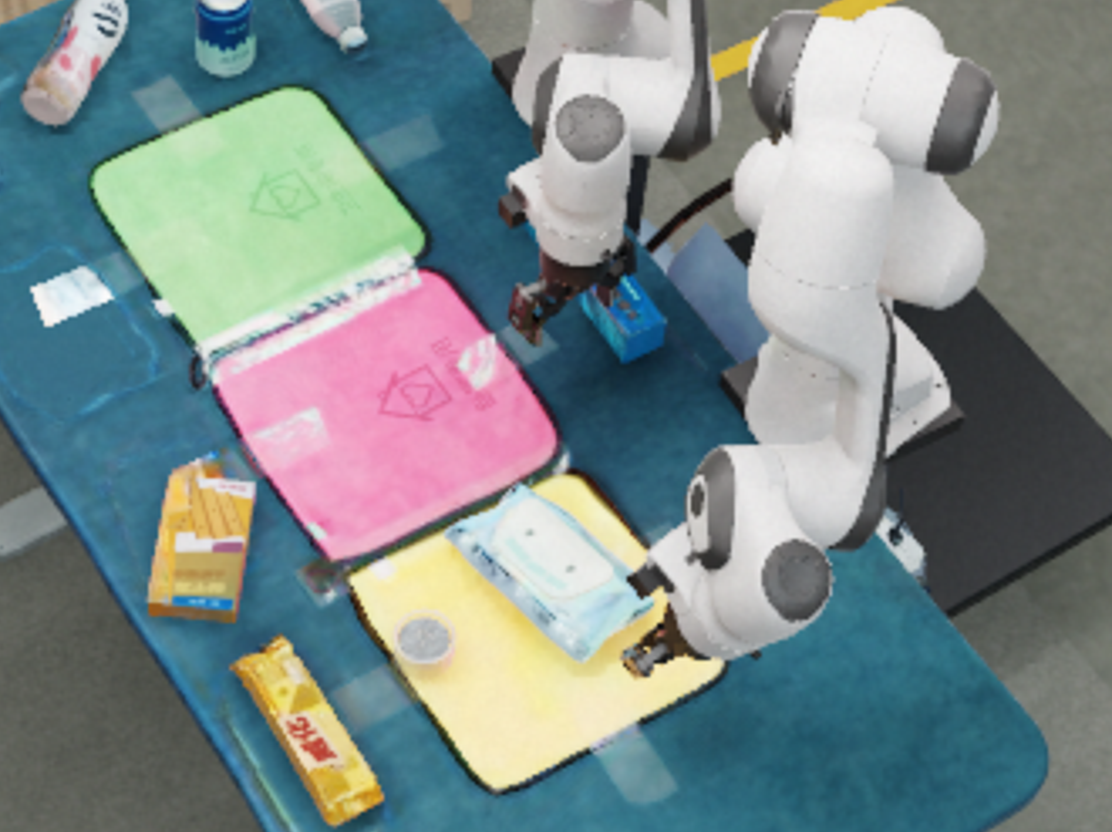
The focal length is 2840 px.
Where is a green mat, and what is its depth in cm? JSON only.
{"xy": [257, 267], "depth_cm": 311.4}
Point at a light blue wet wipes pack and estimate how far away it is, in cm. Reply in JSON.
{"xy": [584, 591], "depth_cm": 283.3}
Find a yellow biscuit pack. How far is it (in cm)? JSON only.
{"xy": [318, 739], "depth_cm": 273.1}
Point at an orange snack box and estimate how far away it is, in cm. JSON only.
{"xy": [183, 570], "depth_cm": 284.8}
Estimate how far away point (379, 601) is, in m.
2.87
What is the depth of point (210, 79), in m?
3.28
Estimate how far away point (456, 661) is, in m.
2.84
